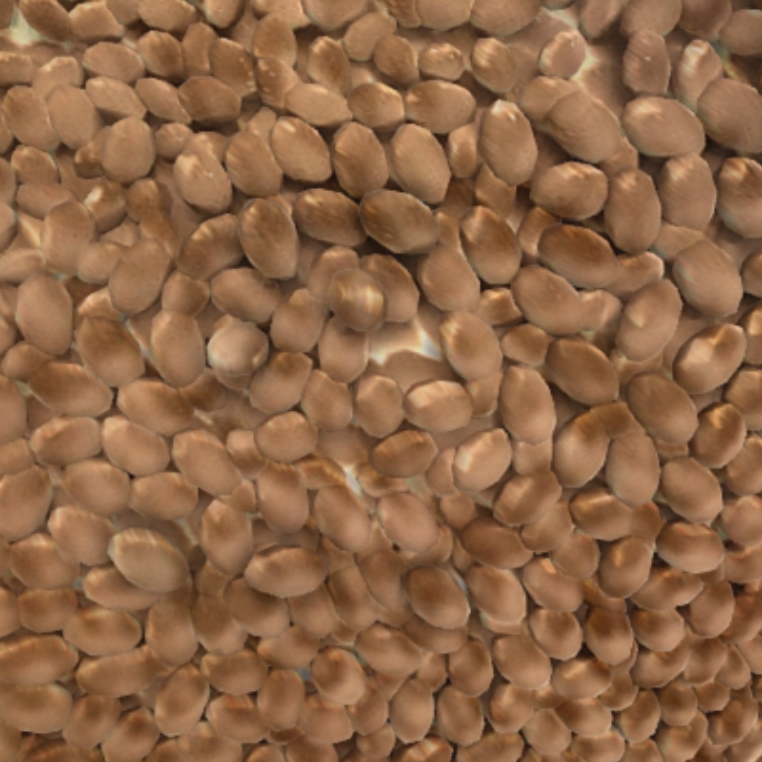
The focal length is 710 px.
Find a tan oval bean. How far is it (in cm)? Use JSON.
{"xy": [134, 545], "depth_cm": 14.7}
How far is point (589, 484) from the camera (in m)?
0.157
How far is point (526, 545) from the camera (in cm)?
15.8
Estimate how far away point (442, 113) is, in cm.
14.6
